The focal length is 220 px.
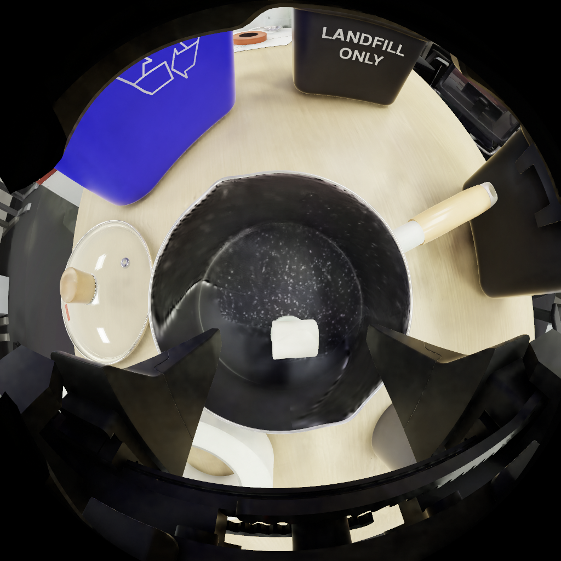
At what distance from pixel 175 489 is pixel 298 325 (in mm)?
119

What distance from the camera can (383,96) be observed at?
218 mm

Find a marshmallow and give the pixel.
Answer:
(291, 334)

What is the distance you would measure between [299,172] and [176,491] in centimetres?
15.9

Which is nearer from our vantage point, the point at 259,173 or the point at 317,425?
the point at 317,425

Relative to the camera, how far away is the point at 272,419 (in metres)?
0.119

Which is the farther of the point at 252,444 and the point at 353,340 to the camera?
the point at 353,340

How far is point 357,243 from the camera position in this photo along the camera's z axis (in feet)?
0.554

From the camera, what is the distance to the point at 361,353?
0.531ft

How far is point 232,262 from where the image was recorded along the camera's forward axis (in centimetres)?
19.7

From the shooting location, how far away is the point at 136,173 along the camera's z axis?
16.9 centimetres

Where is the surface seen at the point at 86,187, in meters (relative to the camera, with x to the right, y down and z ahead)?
(-0.199, -0.095, 0.143)

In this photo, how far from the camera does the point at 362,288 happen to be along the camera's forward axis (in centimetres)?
18.9

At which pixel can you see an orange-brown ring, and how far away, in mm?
(240, 40), 271 mm

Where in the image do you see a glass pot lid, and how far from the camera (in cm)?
(113, 309), 16.9 cm

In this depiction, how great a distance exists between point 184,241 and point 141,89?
14.7 centimetres

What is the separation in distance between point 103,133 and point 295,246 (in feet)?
0.670

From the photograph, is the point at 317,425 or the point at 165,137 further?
the point at 165,137

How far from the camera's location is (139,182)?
181 mm

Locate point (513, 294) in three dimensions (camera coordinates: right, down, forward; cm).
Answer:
(26.4, 1.6, 14.1)
